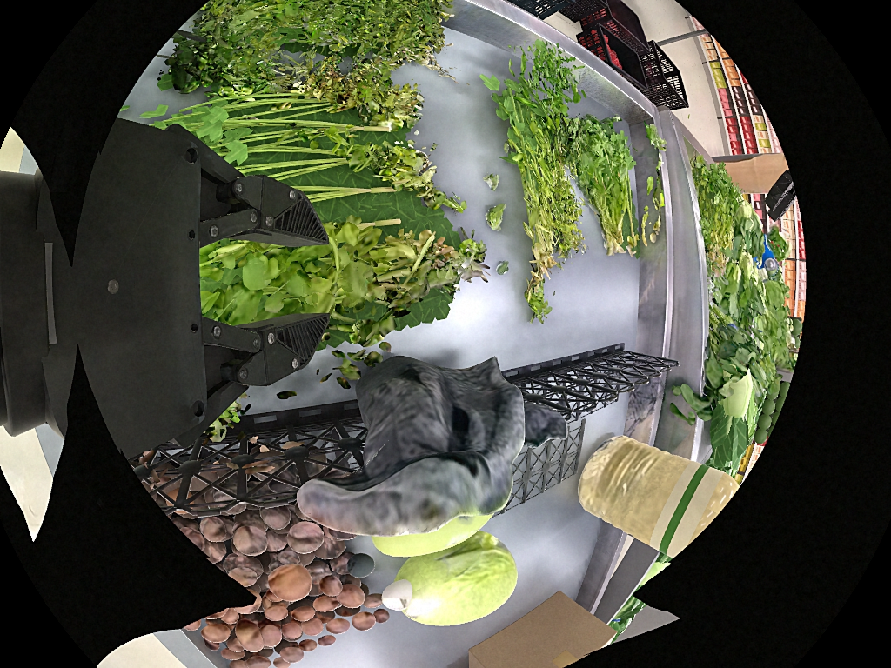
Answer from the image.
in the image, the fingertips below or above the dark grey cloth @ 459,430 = above
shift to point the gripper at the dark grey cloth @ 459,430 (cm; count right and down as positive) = (+9.0, +10.0)
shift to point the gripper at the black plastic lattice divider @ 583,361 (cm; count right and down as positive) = (+27.1, +11.5)
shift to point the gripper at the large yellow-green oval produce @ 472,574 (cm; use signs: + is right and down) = (+10.6, +31.0)
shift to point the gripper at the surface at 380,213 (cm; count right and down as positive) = (+1.2, -6.7)
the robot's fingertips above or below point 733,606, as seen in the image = above
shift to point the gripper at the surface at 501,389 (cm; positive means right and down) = (+12.1, +8.2)
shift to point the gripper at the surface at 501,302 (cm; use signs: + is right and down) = (+13.1, +2.1)
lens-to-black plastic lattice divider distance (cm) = 48.2
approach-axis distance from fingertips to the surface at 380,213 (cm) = 11.2
